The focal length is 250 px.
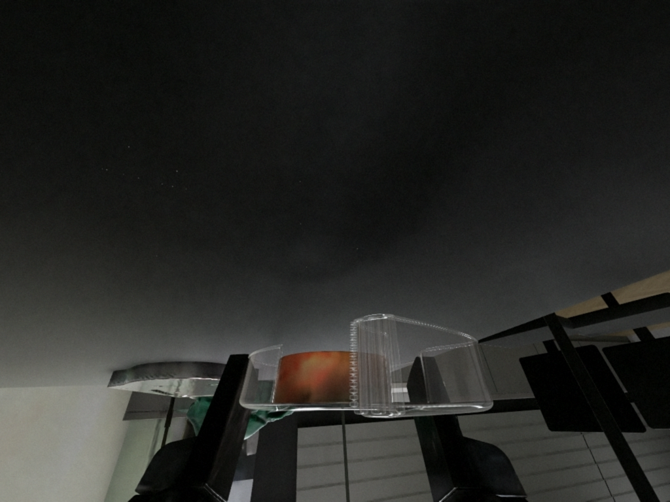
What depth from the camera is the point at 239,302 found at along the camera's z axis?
16.3 centimetres

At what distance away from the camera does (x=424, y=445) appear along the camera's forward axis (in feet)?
0.271

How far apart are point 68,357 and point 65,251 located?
24.7 cm

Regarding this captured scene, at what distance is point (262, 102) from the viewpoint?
0.201 feet

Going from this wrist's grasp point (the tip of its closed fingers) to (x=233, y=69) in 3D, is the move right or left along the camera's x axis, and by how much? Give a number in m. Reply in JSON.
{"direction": "left", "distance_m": 0.021}

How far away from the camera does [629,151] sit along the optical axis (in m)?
0.079

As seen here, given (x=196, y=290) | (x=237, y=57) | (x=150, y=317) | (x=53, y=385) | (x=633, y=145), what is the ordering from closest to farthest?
(x=237, y=57), (x=633, y=145), (x=196, y=290), (x=150, y=317), (x=53, y=385)

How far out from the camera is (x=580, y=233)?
117 mm

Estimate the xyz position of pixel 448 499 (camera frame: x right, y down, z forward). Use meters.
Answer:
(0.030, 0.067, 0.067)

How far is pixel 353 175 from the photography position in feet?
0.267

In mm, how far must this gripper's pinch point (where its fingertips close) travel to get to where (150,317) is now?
149

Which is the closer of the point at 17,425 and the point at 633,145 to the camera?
the point at 633,145

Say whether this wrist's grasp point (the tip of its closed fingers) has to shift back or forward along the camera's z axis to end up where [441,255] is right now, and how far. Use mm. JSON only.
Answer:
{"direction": "forward", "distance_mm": 24}

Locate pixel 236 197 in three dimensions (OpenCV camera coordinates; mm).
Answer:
(-34, -19, 86)

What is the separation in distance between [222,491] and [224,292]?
9.6cm

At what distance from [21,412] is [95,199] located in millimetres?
1627

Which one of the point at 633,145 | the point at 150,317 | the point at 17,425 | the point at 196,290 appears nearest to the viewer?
the point at 633,145

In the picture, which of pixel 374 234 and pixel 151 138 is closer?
pixel 151 138

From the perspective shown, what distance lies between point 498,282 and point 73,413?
202.9 centimetres

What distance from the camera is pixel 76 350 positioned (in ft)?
0.785

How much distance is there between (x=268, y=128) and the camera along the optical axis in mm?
67

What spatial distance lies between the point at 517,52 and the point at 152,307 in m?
0.209

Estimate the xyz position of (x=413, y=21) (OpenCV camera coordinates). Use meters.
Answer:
(0.016, -0.046, 0.050)

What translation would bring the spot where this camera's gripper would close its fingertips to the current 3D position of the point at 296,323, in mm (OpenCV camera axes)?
(-30, 16, 102)

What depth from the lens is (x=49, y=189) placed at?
0.079 metres

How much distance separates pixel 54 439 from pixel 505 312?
1.965 metres

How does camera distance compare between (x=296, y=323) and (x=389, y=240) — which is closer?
(x=389, y=240)
